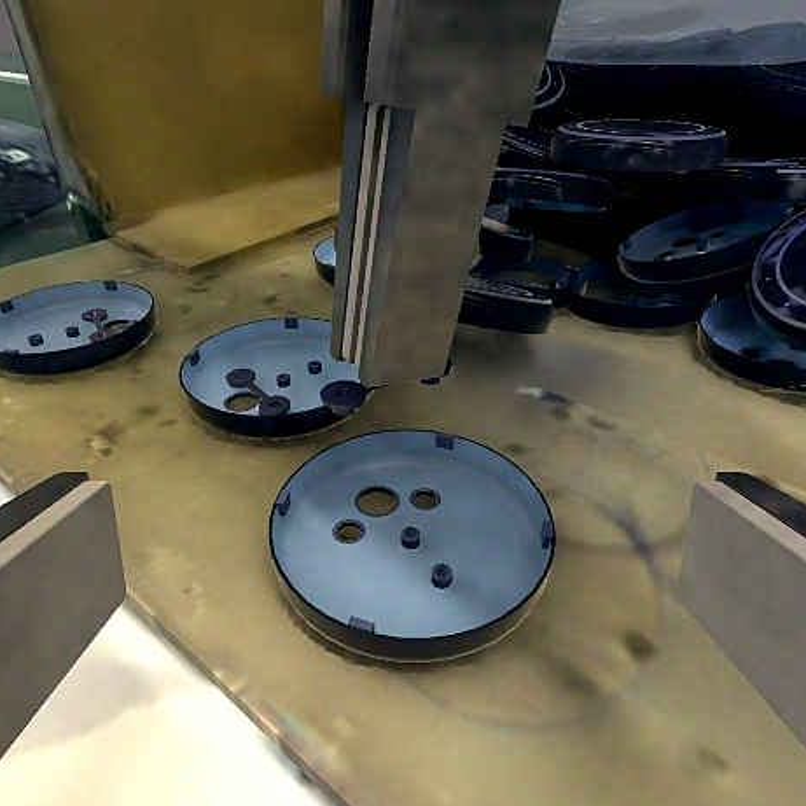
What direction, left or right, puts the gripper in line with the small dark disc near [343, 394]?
Left.
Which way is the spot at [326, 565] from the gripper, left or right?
Left.
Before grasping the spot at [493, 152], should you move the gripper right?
Yep.
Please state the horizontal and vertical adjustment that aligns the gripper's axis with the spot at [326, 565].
0.016 m to the left; 0.032 m down.
